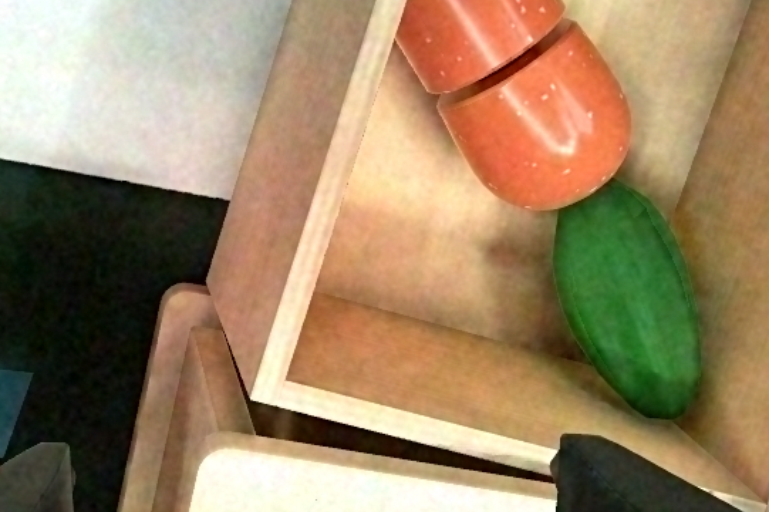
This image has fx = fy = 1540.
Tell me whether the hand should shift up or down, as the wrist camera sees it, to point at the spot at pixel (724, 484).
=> down
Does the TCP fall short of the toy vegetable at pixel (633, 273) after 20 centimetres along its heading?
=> no
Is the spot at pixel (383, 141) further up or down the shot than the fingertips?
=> up
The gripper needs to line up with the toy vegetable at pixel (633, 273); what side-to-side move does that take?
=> 7.8 centimetres right
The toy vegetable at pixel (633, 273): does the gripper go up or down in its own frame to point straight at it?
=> down
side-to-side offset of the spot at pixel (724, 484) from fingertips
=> 8.8 centimetres right
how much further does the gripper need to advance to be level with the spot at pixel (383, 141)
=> approximately 17.8 centimetres
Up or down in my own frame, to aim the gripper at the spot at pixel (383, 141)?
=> down
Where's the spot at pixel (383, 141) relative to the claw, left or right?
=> right
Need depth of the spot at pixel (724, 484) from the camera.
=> approximately 31.2 centimetres
